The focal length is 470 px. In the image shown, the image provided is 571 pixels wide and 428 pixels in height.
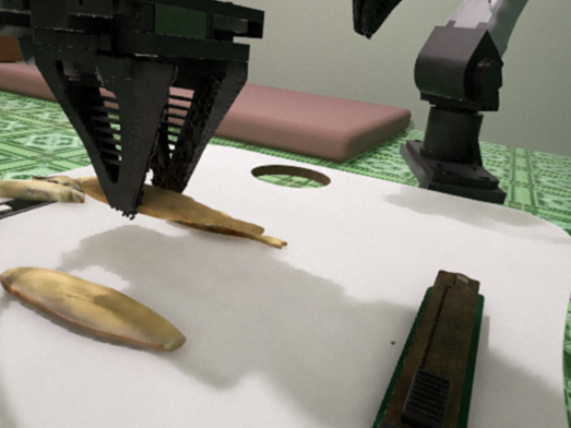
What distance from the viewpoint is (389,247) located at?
324 millimetres

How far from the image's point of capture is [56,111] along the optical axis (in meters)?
1.905

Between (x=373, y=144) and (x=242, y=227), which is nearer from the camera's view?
(x=242, y=227)

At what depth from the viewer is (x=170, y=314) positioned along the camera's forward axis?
219 millimetres

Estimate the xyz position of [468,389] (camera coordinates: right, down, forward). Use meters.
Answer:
(0.068, 0.064, 0.178)

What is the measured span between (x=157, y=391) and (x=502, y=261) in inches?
9.70

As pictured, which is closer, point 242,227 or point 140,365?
point 140,365

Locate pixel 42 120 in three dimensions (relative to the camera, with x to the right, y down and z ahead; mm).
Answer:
(-893, -343, 1723)

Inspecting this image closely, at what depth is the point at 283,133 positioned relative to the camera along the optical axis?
1636mm

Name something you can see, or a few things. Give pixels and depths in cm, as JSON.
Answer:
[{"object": "pale elongated curved chunk", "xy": [70, 194], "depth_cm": 33.0}, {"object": "utility knife", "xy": [443, 393], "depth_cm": 16.7}, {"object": "flat brown wooden paddle", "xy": [173, 209], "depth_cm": 22.7}]

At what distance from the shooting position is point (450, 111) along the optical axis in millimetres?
547

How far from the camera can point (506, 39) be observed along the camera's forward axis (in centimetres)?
53.2

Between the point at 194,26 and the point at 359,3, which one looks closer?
the point at 194,26

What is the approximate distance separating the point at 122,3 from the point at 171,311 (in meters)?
0.132

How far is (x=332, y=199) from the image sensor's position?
41.0 centimetres

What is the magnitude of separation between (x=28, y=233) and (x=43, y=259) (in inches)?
1.49

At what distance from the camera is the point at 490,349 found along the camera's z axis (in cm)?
22.3

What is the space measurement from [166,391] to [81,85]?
0.139 meters
